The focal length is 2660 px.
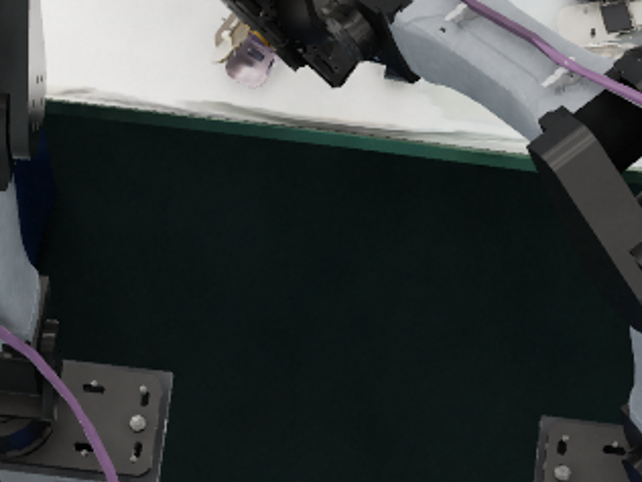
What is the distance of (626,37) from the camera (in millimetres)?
1869

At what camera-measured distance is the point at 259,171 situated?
2674 millimetres

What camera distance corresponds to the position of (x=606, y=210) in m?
1.393

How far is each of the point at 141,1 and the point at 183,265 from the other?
31.12 inches

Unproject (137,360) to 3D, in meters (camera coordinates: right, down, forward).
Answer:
(-0.181, 0.118, 2.621)

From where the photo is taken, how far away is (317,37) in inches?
66.82

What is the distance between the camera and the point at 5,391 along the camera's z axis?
65.93 inches

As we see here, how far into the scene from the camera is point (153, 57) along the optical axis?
187.0cm

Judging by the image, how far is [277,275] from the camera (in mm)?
2644

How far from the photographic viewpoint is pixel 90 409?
1778 millimetres

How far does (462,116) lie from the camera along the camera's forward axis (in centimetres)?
185.8

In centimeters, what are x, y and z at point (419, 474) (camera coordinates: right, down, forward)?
(9.6, 22.8, 259.0)

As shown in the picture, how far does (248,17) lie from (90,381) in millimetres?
269

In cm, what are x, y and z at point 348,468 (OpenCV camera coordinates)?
(2.7, 22.2, 259.1)

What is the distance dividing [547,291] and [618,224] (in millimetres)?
1248
